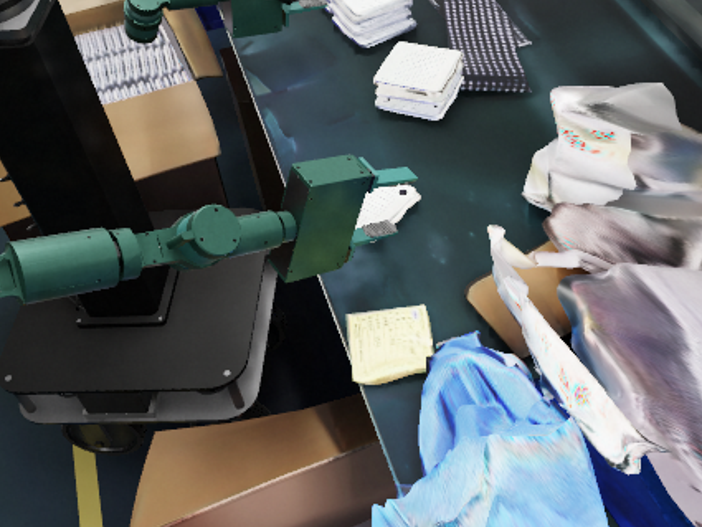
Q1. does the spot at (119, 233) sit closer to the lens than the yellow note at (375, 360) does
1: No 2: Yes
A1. 2

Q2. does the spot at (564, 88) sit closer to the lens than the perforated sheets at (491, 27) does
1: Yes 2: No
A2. 1

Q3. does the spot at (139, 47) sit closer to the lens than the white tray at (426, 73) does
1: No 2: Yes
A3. 1

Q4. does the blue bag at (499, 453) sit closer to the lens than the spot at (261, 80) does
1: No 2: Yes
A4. 2

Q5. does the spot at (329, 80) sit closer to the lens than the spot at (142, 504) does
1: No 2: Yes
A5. 1

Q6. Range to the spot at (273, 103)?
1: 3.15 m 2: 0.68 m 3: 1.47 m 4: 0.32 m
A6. 3

